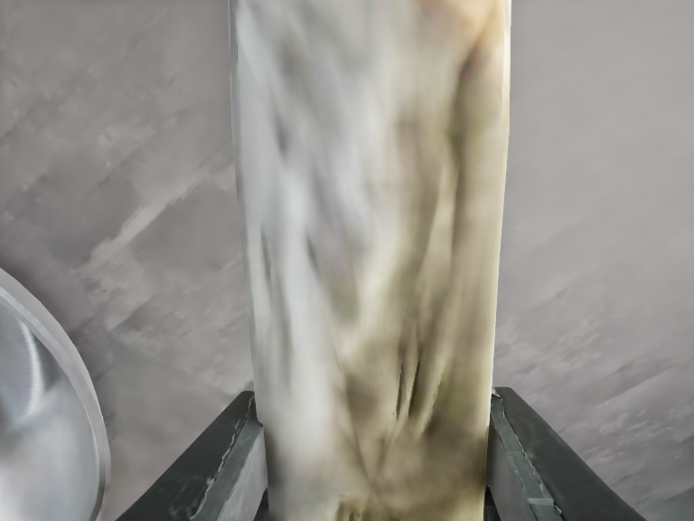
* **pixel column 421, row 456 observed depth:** 8.7 cm
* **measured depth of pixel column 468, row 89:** 7.1 cm
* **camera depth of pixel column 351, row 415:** 8.6 cm
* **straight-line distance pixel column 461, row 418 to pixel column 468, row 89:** 3.9 cm
